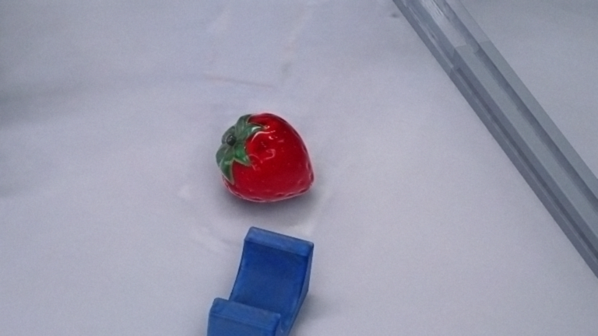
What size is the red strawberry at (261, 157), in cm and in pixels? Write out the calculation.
Physical size ≈ 4.2 cm
Endpoints: (247, 114), (276, 200)
Size in pixels = √((276 − 247)² + (200 − 114)²) = 91 px
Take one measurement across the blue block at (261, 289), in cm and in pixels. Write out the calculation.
Physical size ≈ 3.1 cm
Endpoints: (235, 278), (300, 307)
Size in pixels = √((300 − 235)² + (307 − 278)²) = 71 px
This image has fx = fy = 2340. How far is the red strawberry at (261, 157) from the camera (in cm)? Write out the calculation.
Distance from the camera = focal length × physical size ÷ size in pixels = 2340 × 4.2 ÷ 91 = 108.0 cm
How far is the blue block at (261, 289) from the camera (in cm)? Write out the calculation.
Distance from the camera = focal length × physical size ÷ size in pixels = 2340 × 3.1 ÷ 71 = 102.2 cm
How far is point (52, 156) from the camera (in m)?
1.10
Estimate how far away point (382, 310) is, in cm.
103.7
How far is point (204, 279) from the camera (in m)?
1.04
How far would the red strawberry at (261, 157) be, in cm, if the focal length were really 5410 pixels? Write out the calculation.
Distance from the camera = focal length × physical size ÷ size in pixels = 5410 × 4.2 ÷ 91 = 249.7 cm
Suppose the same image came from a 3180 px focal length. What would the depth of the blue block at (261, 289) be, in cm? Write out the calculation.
Distance from the camera = focal length × physical size ÷ size in pixels = 3180 × 3.1 ÷ 71 = 138.8 cm
